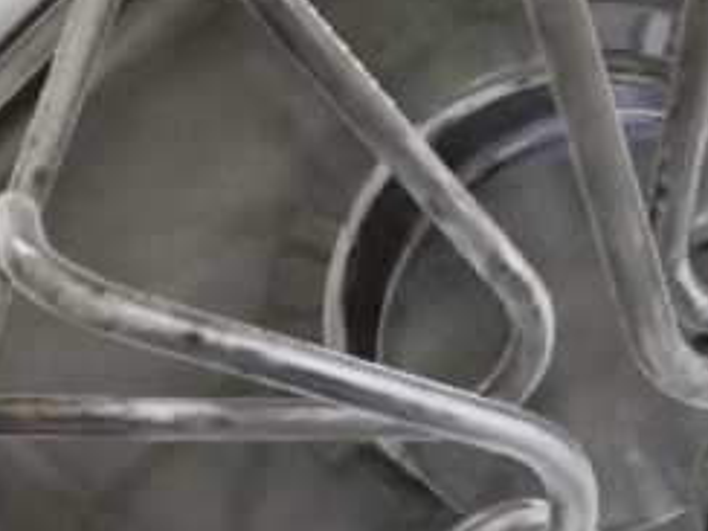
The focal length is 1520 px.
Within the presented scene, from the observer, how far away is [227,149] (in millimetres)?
284

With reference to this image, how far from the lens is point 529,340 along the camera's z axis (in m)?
0.248

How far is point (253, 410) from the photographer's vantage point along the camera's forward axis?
241 millimetres

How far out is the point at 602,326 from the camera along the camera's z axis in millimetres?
282

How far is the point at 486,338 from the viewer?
0.911ft

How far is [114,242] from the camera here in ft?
0.934

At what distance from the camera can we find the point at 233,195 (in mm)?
288

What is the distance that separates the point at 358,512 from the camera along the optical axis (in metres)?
0.317

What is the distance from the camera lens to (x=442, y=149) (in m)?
0.286
